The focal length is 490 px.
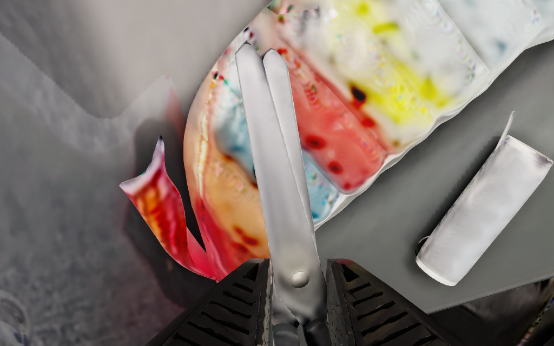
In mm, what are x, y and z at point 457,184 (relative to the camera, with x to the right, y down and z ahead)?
(67, 4, 180)

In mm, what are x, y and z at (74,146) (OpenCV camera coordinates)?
(-66, -9, 158)

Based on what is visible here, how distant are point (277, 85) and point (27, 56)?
98 mm

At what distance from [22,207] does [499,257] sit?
180 millimetres

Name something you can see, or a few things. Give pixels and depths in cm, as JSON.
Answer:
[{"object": "white thread spool", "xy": [489, 185], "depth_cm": 16.5}, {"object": "black handled scissors", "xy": [293, 293], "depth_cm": 10.2}]

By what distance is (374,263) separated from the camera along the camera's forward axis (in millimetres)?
191

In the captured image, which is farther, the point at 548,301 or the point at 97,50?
the point at 548,301

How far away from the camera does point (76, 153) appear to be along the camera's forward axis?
15.9 centimetres

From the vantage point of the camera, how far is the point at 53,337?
0.622 ft

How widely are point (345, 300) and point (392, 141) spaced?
0.238 ft

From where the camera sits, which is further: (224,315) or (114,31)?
(114,31)

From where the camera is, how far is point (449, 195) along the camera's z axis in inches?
7.15

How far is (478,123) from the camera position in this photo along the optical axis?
17.0cm

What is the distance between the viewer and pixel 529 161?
160mm

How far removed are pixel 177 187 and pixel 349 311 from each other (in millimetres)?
99

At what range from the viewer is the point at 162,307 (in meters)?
0.189

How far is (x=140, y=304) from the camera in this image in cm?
18.7

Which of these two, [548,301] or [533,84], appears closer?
[533,84]
